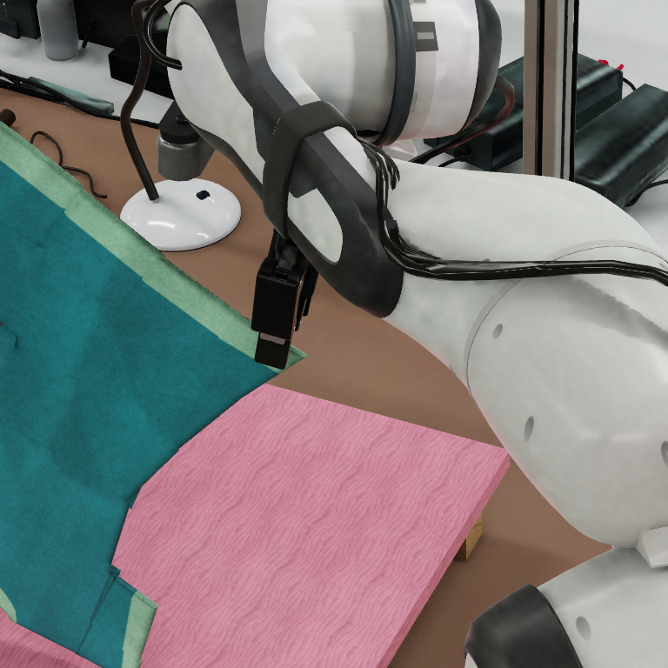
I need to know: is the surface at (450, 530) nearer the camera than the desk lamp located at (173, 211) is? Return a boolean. True
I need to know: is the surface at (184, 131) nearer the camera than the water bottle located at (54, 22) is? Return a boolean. True
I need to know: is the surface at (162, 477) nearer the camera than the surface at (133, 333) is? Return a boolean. False
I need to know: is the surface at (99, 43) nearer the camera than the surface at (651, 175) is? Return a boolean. False
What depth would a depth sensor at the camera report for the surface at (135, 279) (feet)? 4 feet.
